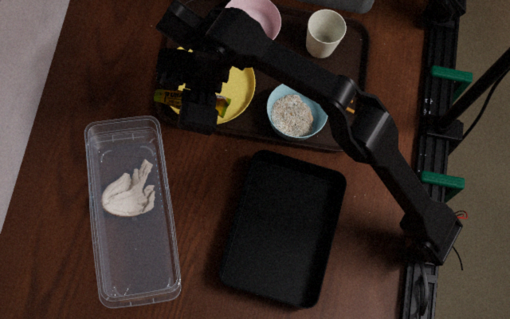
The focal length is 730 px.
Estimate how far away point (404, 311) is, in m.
1.330
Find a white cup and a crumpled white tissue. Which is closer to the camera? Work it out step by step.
White cup: at (331, 26), depth ≈ 148.1 cm
Crumpled white tissue: at (118, 200), depth ≈ 132.6 cm
Comparison: 132.6 < 148.1
Closer: crumpled white tissue
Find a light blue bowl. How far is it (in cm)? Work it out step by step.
Pixel: (281, 91)
Opposite edges: (267, 102), (318, 130)
Span in the image = √((318 − 267)² + (130 − 102)²) = 58 px
Physical span ≈ 11.4 cm
Depth = focal length × physical span ÷ span in the image = 730 × 11.4 ÷ 58 = 143.5 cm
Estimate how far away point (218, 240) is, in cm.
136.0
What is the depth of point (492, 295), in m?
2.157
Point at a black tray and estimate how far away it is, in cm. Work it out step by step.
Pixel: (278, 232)
Opposite edges: (264, 297), (304, 161)
Span in the image = √((304 − 264)² + (297 − 161)²) = 142 px
Physical span ≈ 26.6 cm
Depth = focal length × physical span ÷ span in the image = 730 × 26.6 ÷ 142 = 136.7 cm
